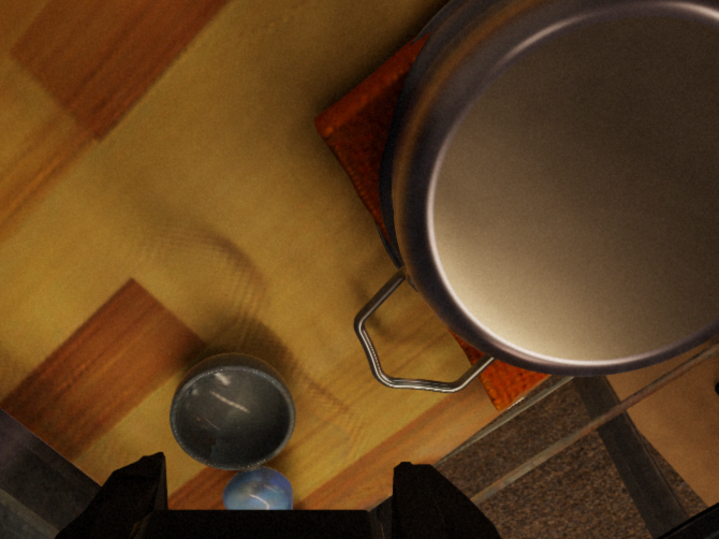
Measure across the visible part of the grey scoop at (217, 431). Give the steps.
Physical span ~ 3.4 cm
Edges: (171, 431), (293, 431)
Apparent span = 293 - 171 = 122 px
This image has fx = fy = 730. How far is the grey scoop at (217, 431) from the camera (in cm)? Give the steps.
Distance from the camera = focal length * physical span / apparent span = 730 * 3.4 / 122 = 20.3 cm
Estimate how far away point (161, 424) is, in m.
0.225
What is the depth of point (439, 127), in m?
0.144
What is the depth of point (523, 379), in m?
0.200
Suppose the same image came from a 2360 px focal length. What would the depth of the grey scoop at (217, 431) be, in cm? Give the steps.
Distance from the camera = focal length * physical span / apparent span = 2360 * 3.4 / 122 = 65.8 cm
